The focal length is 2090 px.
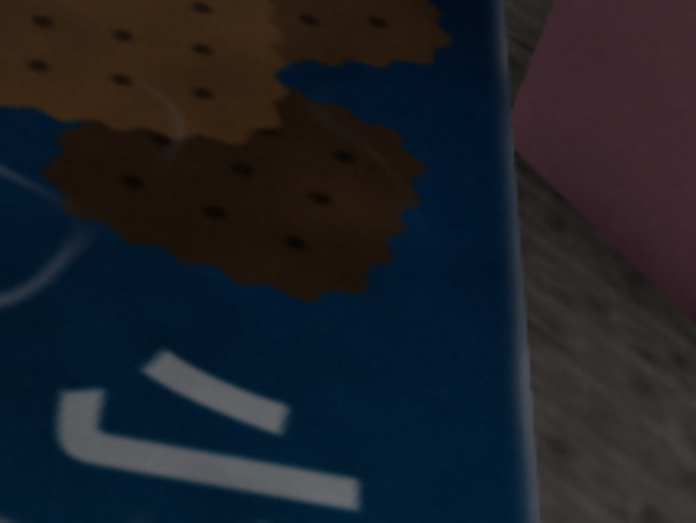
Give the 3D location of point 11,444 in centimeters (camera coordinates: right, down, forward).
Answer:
(-2.0, 1.1, 12.8)

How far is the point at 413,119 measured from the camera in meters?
0.168

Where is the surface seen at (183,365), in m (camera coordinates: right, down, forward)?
(-0.011, 0.007, 0.137)

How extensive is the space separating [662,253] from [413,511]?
105 mm

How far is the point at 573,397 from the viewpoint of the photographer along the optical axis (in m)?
0.214

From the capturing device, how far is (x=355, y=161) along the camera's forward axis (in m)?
0.161

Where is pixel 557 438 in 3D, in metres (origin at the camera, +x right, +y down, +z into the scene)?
(0.021, 0.018, 0.209)

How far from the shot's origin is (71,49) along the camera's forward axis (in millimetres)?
162

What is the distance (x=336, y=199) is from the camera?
0.513 ft

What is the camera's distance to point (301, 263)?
0.490 ft

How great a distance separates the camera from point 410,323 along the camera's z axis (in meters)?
0.147

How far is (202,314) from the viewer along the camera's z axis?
0.465 ft

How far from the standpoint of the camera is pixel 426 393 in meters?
0.142
